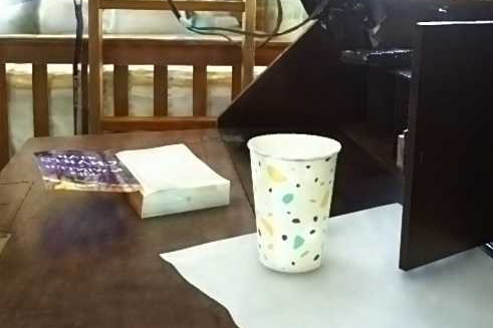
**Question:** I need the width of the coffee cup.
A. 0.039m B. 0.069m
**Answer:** B. 0.069m

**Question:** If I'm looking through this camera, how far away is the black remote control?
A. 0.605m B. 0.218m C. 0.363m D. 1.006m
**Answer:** D. 1.006m

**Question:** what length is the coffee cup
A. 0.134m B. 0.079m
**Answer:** A. 0.134m

